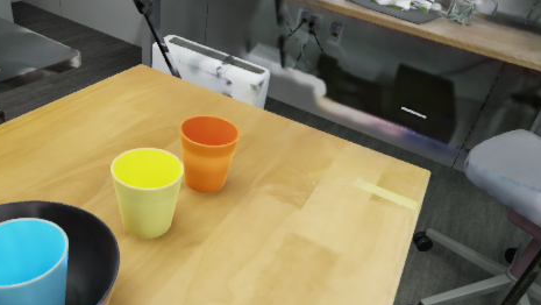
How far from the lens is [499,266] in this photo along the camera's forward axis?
1.447 metres

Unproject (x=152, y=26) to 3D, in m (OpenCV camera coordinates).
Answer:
(-0.280, -0.300, 1.053)

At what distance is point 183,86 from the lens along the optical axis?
0.840m

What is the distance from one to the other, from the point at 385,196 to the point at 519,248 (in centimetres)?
126.2

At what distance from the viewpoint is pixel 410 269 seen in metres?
1.602

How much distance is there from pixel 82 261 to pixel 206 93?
0.458 metres

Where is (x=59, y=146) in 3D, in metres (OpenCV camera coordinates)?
(-0.300, -0.009, 0.621)

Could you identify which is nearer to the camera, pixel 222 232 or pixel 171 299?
pixel 171 299

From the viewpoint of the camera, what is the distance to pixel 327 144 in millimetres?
749

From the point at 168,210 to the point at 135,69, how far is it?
470mm

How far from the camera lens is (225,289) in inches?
18.15

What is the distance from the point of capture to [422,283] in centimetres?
155.4

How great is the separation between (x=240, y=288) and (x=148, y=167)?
0.585 feet

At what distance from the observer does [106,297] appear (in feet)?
1.168

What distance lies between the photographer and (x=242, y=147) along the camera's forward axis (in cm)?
69.9

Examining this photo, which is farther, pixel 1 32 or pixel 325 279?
pixel 1 32

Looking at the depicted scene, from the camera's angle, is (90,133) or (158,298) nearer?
(158,298)
